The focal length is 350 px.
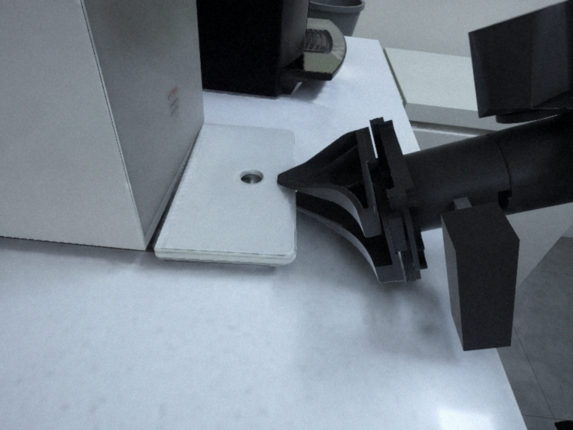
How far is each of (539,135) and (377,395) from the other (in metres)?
0.182

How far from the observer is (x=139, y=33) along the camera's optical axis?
20.2cm

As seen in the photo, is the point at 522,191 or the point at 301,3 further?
the point at 301,3

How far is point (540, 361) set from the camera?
46.02 inches

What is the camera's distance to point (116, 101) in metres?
0.184

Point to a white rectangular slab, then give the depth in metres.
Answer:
[213,206], 0.277 metres

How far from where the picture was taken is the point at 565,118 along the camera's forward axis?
0.215 m

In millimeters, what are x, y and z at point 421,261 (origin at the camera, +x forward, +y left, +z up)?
(246, -94, -32)

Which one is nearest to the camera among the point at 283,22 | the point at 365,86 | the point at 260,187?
the point at 260,187

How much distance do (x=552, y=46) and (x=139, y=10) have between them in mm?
223

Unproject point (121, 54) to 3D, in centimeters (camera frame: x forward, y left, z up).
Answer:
(18.3, 8.6, 8.3)

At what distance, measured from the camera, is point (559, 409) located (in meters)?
1.058

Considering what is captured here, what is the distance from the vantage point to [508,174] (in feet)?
0.703

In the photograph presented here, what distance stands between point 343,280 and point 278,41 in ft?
1.055

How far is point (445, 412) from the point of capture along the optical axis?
0.201m

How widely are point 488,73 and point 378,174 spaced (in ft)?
0.281

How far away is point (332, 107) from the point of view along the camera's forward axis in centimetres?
48.9

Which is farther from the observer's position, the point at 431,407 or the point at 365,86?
the point at 365,86
